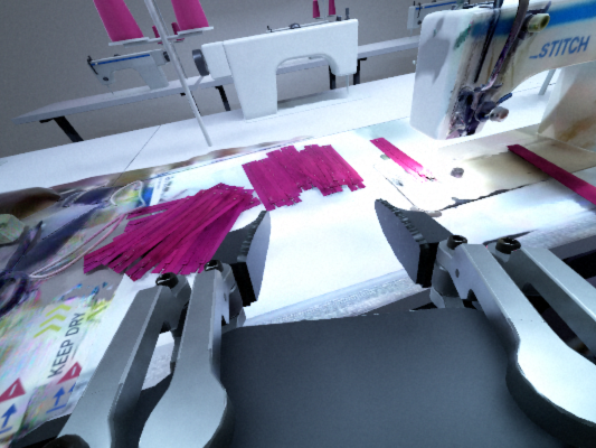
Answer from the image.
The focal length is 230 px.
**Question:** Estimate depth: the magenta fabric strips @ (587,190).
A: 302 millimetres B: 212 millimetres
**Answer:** A

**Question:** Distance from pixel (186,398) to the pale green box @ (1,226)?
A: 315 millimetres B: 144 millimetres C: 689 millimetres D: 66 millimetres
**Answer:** C

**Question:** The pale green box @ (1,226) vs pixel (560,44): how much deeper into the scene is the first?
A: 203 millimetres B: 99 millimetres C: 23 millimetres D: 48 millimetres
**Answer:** A

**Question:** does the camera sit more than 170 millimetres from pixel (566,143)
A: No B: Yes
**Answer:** B

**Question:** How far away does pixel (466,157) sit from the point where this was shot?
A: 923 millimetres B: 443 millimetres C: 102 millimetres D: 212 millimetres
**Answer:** B

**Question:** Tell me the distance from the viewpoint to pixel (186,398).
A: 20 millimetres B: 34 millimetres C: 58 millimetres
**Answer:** B

